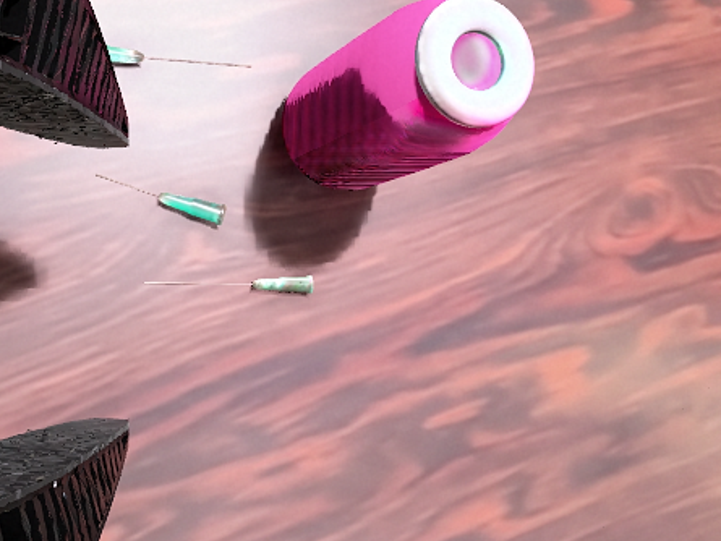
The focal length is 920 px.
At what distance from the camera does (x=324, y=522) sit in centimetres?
30.6

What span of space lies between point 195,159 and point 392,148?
8.5 centimetres

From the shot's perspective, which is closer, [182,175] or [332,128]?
[332,128]

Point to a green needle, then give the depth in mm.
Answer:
[198, 204], 288 mm

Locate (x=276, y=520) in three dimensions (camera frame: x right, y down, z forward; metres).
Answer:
(-0.028, 0.082, 0.300)

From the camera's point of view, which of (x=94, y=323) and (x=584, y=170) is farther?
(x=584, y=170)

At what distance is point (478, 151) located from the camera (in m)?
0.329

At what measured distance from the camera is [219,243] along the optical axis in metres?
0.296

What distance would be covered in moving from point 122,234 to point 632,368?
0.196 metres

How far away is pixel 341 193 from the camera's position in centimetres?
31.0

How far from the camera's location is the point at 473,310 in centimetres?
32.7

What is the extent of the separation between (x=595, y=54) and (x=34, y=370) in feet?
0.746

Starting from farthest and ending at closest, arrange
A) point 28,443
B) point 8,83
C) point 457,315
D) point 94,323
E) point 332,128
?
point 457,315 > point 94,323 > point 332,128 > point 28,443 > point 8,83

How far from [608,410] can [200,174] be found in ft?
0.578

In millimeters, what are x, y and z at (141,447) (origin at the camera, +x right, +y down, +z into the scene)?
(-67, 55, 286)

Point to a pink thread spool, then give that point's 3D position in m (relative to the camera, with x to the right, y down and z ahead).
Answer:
(389,120), at (0.007, -0.036, 0.223)

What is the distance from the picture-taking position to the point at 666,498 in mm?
355

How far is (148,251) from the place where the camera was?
0.946 feet

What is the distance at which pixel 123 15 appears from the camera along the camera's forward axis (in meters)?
0.288
